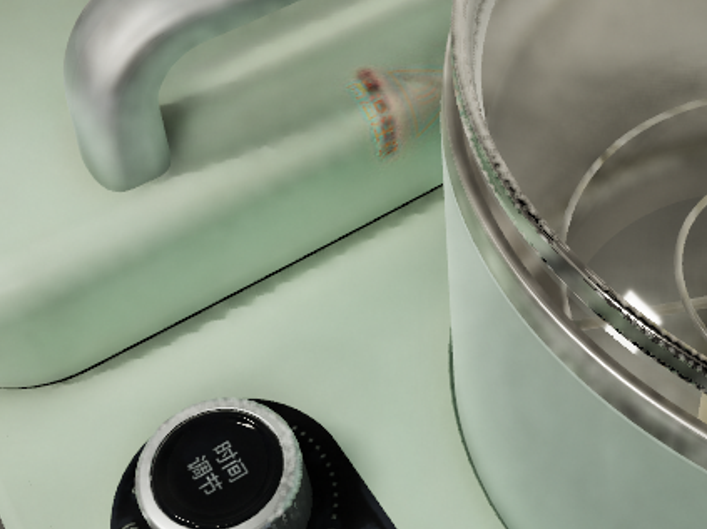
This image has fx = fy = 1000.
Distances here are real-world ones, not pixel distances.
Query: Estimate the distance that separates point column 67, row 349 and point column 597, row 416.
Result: 13.3 centimetres
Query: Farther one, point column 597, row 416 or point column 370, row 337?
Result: point column 370, row 337
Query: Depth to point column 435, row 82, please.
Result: 23.9 centimetres
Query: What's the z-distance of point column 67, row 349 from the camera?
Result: 22.6 centimetres
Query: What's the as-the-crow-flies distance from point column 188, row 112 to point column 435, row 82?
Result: 5.8 centimetres
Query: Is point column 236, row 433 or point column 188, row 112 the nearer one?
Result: point column 236, row 433
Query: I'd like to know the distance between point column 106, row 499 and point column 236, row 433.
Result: 3.6 centimetres
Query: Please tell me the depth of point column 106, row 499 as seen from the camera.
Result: 21.5 centimetres
